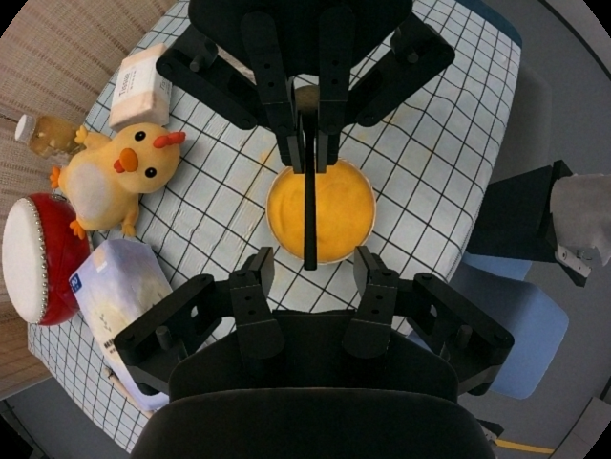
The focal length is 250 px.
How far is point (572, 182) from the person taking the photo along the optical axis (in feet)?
0.787

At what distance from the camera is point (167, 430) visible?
2.2 centimetres

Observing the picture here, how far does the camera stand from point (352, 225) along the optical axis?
0.259m

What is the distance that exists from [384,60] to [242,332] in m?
0.126

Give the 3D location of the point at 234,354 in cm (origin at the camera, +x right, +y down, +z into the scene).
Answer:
(-2.1, 3.6, 6.4)

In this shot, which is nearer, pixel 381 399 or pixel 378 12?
pixel 381 399

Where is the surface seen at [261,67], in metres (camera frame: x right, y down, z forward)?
(-0.017, -0.062, 0.080)

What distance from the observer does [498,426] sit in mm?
272

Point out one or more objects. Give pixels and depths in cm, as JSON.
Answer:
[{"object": "yellow plush toy", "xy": [110, 202], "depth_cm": 24.4}]

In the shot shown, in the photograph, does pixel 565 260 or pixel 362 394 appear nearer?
pixel 362 394

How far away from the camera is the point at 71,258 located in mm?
256

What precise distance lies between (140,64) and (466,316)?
0.471 meters

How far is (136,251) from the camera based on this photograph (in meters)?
0.269

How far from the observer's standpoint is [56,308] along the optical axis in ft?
0.755

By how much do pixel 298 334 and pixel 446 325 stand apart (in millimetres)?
57

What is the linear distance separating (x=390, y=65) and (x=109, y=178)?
1.014 feet

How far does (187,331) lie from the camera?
0.087 metres

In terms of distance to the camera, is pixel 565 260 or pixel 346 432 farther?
pixel 565 260
